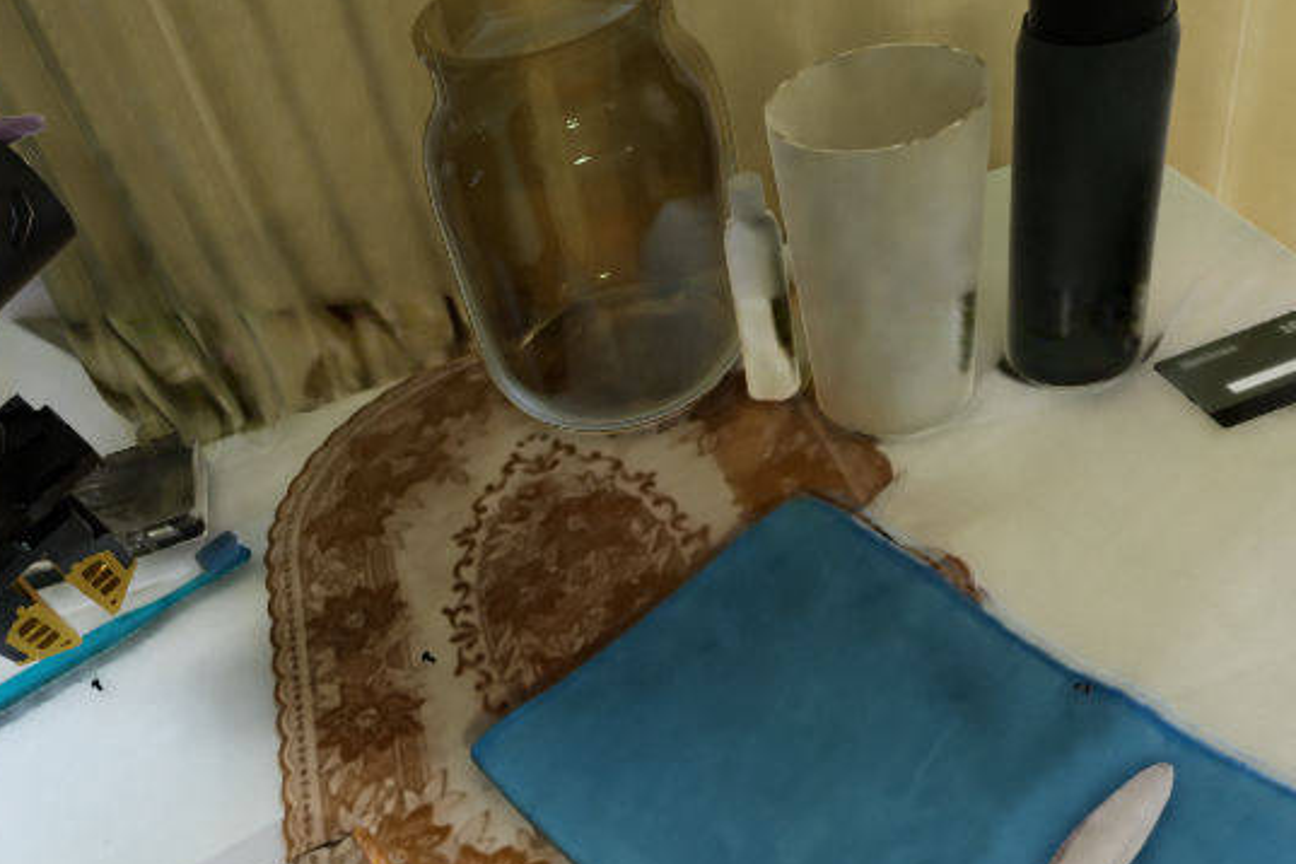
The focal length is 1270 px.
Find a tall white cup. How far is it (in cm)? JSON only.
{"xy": [923, 148], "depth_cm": 47.6}
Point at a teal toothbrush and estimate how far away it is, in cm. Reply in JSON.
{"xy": [8, 696], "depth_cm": 60.1}
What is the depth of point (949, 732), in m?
0.462
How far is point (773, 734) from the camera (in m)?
0.480
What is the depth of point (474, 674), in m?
0.547
